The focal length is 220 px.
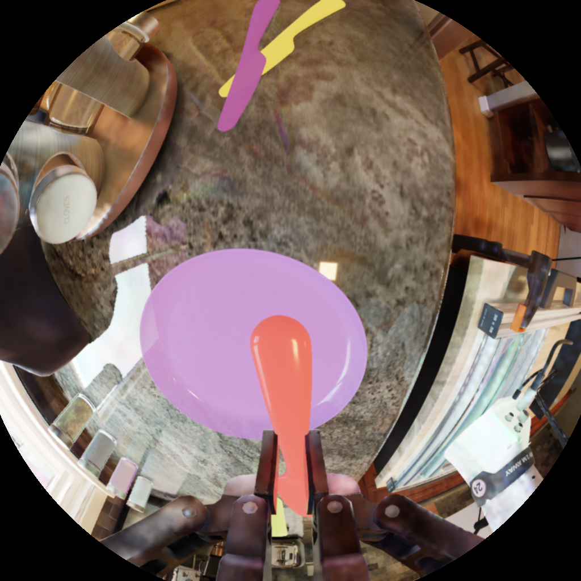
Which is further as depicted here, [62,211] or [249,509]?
[62,211]

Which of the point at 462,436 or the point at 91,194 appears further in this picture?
the point at 462,436

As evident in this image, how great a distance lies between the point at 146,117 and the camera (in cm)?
9.0

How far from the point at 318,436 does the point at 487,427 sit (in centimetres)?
36.2

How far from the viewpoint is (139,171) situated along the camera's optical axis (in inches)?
4.24

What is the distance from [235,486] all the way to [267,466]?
1.5cm

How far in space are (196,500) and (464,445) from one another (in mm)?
406

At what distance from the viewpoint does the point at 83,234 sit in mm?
111

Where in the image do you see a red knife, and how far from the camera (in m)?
(283, 398), 0.078 m

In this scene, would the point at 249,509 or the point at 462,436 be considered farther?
the point at 462,436

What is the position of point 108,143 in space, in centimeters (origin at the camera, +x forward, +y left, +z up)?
(9.3, 13.4, 10.8)

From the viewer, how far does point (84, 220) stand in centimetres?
8.5

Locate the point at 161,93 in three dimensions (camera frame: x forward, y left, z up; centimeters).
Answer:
(8.5, 8.8, 13.4)

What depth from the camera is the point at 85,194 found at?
7.5 cm

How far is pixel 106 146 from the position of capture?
93 mm

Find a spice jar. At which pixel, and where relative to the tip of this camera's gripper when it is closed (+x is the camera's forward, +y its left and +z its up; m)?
(71, 201), offset (-0.022, 0.120, 0.124)

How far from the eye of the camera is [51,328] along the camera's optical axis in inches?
4.77

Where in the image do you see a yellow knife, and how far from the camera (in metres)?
(284, 49), 0.094 metres

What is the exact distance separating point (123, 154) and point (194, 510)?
0.193 meters

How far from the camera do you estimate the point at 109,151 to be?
9.5 centimetres

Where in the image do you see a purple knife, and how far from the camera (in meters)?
(238, 97), 0.105 meters
